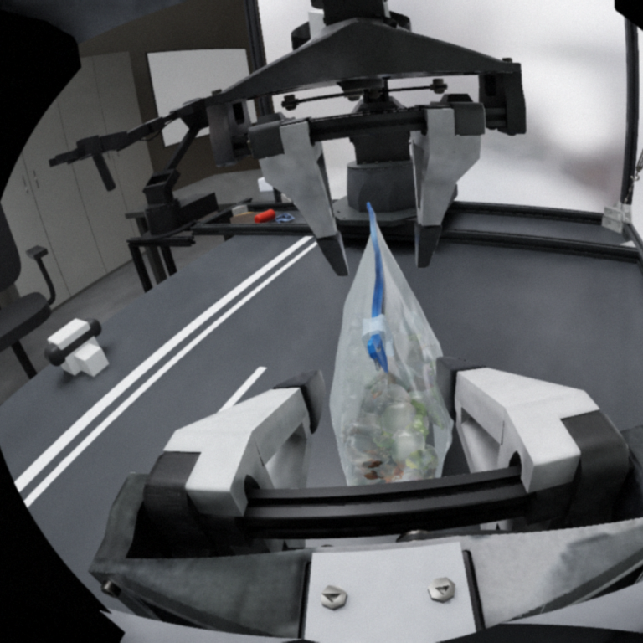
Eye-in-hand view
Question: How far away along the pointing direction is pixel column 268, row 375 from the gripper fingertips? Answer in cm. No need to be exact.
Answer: 17 cm

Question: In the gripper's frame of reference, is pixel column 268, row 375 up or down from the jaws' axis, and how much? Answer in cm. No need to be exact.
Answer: Down: 12 cm

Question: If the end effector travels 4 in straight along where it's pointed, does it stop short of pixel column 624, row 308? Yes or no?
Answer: Yes

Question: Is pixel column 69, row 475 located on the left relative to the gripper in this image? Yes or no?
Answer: Yes

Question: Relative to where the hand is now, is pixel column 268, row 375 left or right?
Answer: Left

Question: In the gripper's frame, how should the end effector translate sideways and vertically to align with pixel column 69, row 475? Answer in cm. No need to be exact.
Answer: Left: 27 cm and down: 15 cm

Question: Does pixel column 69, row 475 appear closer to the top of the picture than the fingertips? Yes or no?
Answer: No

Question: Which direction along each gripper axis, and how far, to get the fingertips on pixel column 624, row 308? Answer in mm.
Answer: Right: 307 mm, down: 69 mm and forward: 221 mm

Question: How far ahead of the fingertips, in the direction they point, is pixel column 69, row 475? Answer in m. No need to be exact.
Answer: 0.04 m

